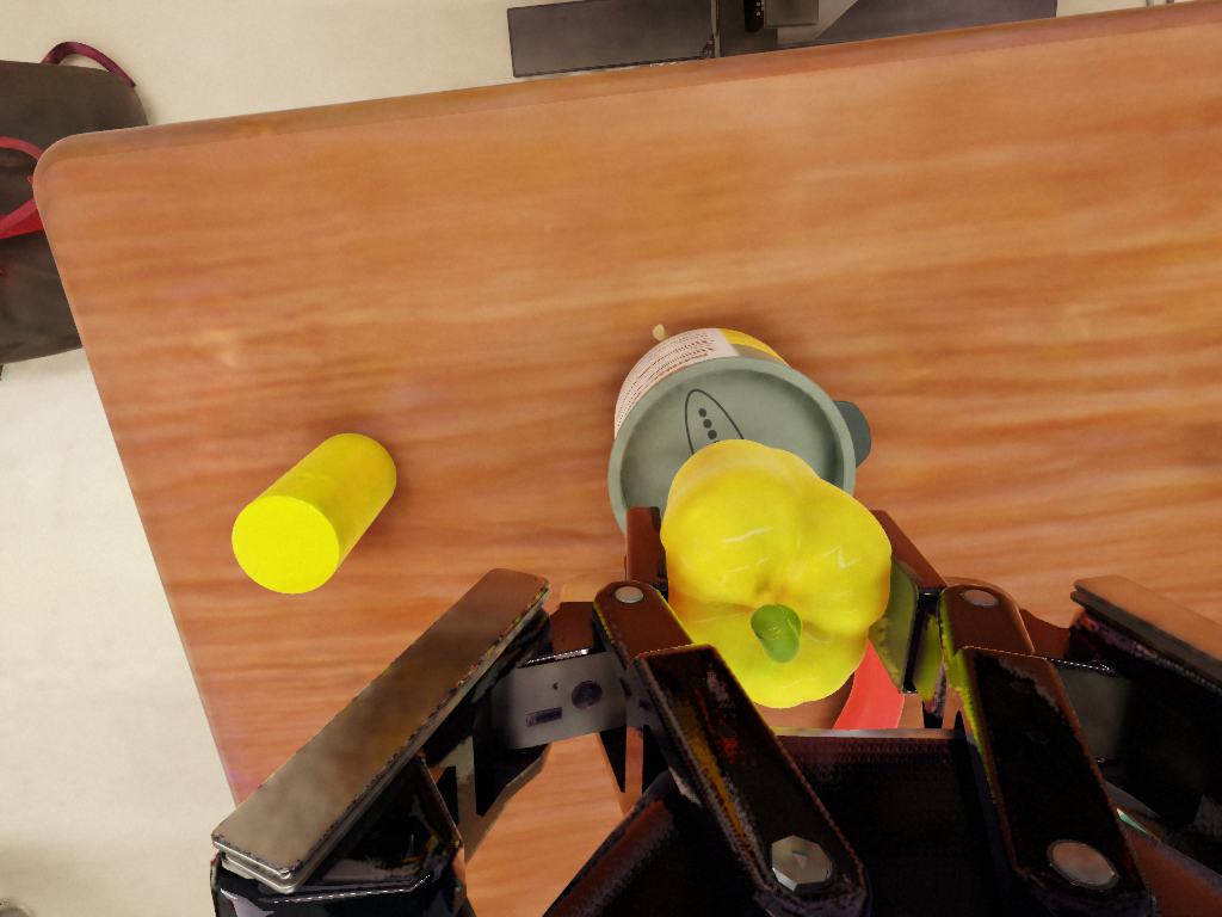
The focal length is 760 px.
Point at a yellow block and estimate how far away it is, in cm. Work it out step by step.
Position in the image: (313, 514)
Edge pixels: (281, 477), (352, 547)
Apparent size = sqrt((352 - 281)^2 + (547 - 477)^2) = 100 px
True size ≈ 2.8 cm
Distance from the camera = focal length * true size / apparent size = 760 * 2.8 / 100 = 21.3 cm
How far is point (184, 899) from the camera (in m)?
1.334
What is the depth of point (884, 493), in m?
0.265
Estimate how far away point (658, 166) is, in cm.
23.2
